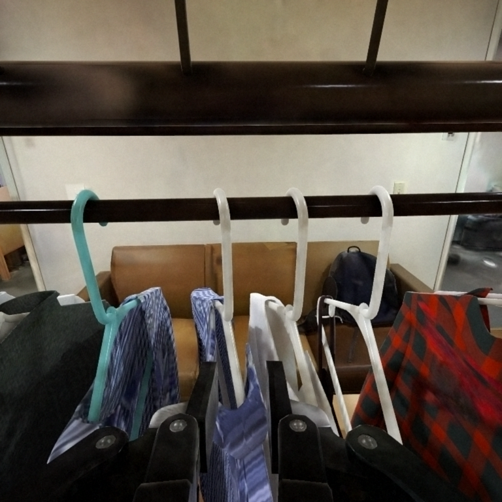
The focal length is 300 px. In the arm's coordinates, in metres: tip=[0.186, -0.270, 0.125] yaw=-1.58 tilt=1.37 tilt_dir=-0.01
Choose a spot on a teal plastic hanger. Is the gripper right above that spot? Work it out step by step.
Teal plastic hanger: pixel (114, 316)
Where the gripper would land: (246, 499)
Error right in the picture ≈ -0.107 m
Error up in the picture ≈ 0.102 m
Picture right, in the arm's axes = (cos(yaw), sin(yaw)) = (cos(-1.58), sin(-1.58)) = (-0.009, -1.000)
Picture up, in the arm's axes = (-sin(yaw), cos(yaw)) = (1.000, -0.009)
Move = error right × picture right + error up × picture up = -0.107 × (-0.009, -1.000) + 0.102 × (1.000, -0.009) = (0.103, 0.106) m
Goal = tip + move = (0.186, -0.270) + (0.103, 0.106) = (0.289, -0.164) m
Distance to move = √(0.103² + 0.106²) = 0.148 m
Lined up (within 0.02 m)? 0.148 ≥ 0.02, so no
